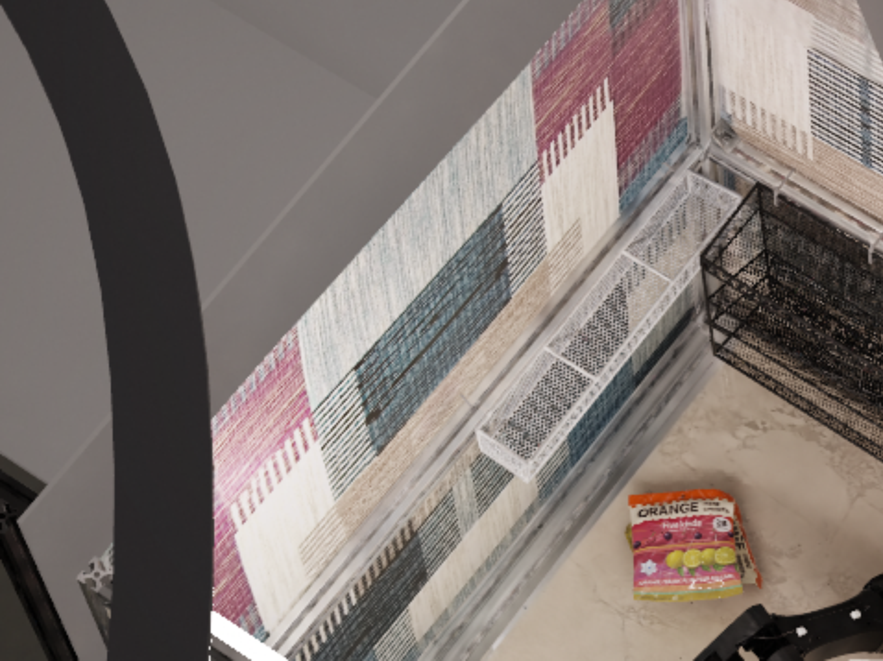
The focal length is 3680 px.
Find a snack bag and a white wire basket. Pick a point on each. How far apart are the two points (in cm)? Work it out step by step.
Snack bag: at (693, 543), depth: about 456.4 cm
White wire basket: at (492, 442), depth: about 429.1 cm
Difference across the image: about 27.7 cm
Depth difference = 456.4 - 429.1 = 27.3 cm
Total distance = sqrt(difference across the image^2 + depth difference^2) = sqrt(27.7^2 + 27.3^2) = 38.9 cm
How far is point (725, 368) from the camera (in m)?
4.77
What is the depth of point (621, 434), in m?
4.78
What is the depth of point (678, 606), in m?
4.61
